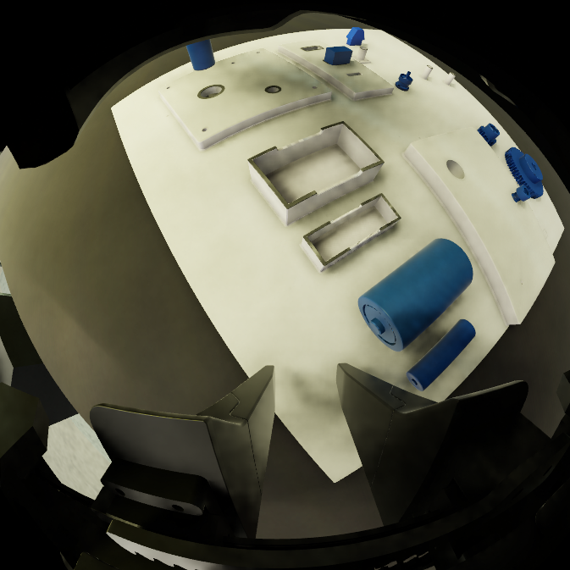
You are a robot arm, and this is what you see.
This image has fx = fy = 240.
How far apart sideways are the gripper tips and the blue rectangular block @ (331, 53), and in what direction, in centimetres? right 3 cm
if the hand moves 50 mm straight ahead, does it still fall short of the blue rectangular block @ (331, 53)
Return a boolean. true
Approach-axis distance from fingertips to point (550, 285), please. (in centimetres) roughly 4 cm
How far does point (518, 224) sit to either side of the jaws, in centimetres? right 18 cm
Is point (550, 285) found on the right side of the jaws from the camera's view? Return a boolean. true
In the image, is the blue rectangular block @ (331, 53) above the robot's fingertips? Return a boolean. true
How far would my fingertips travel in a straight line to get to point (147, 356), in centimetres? roughly 10 cm
